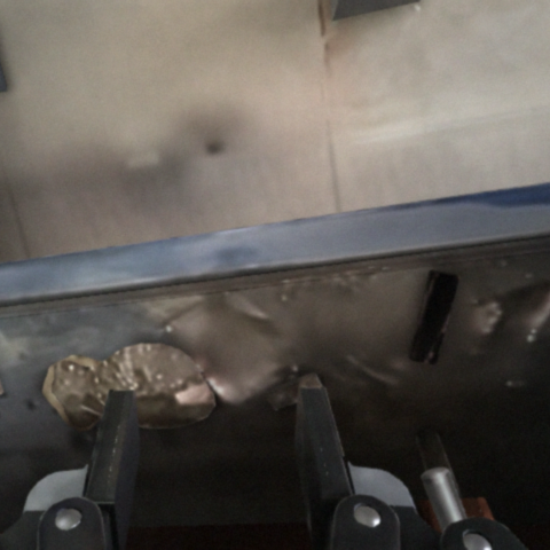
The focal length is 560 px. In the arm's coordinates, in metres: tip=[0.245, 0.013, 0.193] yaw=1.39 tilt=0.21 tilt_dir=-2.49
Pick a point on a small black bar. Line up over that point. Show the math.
Small black bar: pixel (435, 316)
Where the gripper would land: (265, 246)
Offset right in the picture ≈ 0.107 m
Offset up in the picture ≈ -0.052 m
Picture right, in the arm's axes = (cos(yaw), sin(yaw)) = (cos(1.39), sin(1.39)) = (0.180, 0.984)
Picture up, in the arm's axes = (-sin(yaw), cos(yaw)) = (-0.984, 0.180)
Move = offset right × picture right + offset up × picture up = 0.107 × (0.180, 0.984) + (-0.052) × (-0.984, 0.180) = (0.070, 0.096) m
New position = tip + move = (0.245, 0.013) + (0.070, 0.096) = (0.315, 0.109) m
Length of the move = √(0.070² + 0.096²) = 0.119 m
Lined up before the move (within 0.02 m)? 0.119 ≥ 0.02, so no
